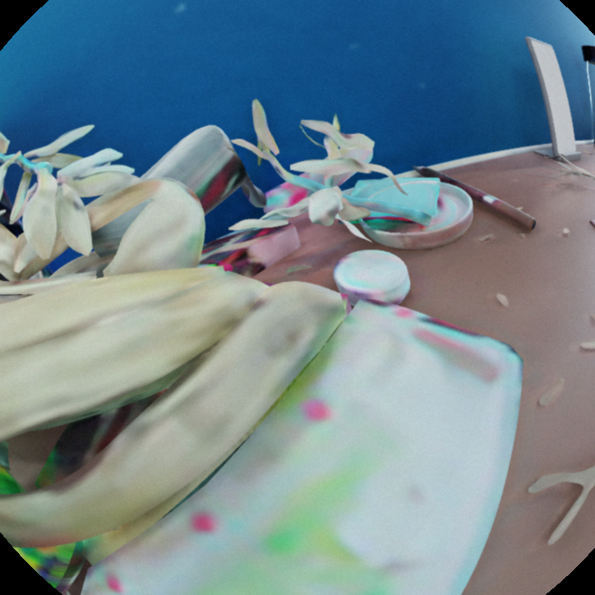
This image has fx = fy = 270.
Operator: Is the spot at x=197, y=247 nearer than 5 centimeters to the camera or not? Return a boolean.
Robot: False
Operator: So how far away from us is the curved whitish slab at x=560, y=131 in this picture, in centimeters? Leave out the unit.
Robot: 15.9
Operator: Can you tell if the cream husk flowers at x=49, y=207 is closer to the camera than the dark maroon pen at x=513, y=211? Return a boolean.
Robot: True
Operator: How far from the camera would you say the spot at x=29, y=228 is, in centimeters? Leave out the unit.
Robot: 6.9
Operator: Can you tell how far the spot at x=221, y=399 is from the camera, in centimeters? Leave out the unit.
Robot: 5.7
